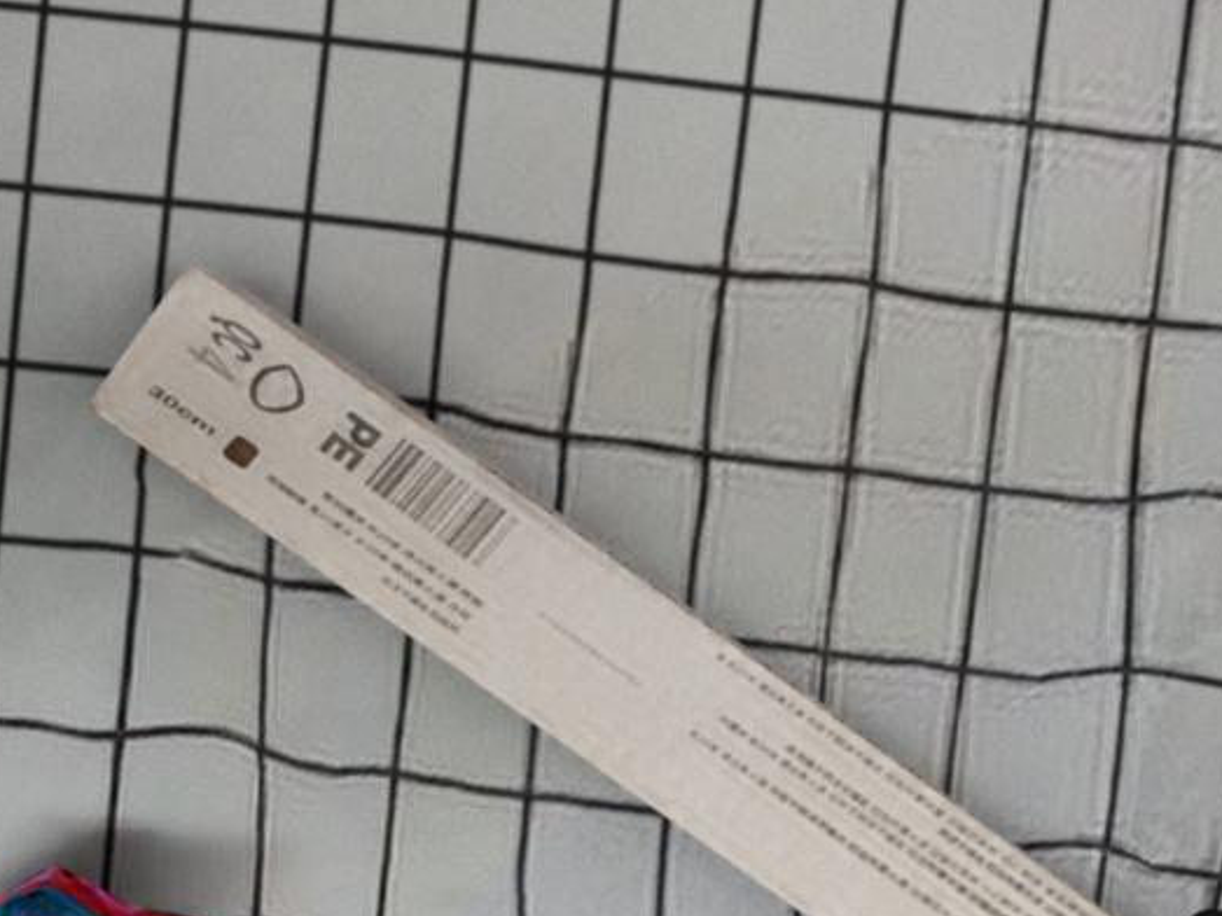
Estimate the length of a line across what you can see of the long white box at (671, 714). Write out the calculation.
True size: about 4.3 cm
Endpoints: (621, 785), (728, 635)
Apparent size = sqrt((728 - 621)^2 + (785 - 635)^2) = 184 px
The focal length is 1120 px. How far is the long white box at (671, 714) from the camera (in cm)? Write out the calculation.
Depth = focal length * true size / apparent size = 1120 * 4.3 / 184 = 26.2 cm
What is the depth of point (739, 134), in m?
0.30
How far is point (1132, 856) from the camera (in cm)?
30.3
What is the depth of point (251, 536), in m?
0.30
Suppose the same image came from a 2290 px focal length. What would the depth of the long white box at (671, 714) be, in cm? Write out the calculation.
Depth = focal length * true size / apparent size = 2290 * 4.3 / 184 = 53.5 cm
